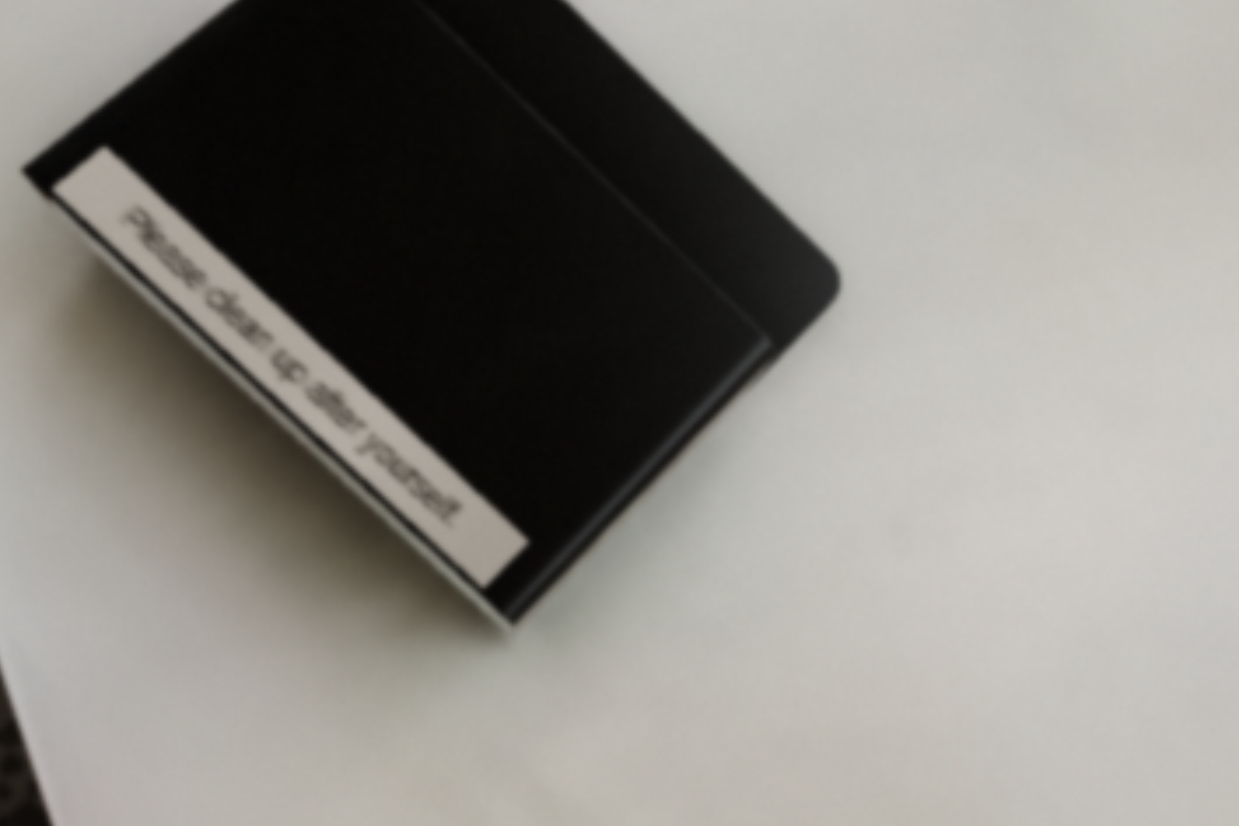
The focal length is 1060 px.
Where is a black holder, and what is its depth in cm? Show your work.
Pixel: (498, 309)
Opposite edges: (213, 14), (680, 461)
Size in the image = √((680 - 213)² + (461 - 14)²) = 646 px
Physical size ≈ 12.4 cm
Depth = focal length × physical size / size in the image = 1060 × 12.4 / 646 = 20.3 cm
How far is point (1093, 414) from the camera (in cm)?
27.5
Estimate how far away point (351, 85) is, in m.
0.208
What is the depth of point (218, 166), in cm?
20.1
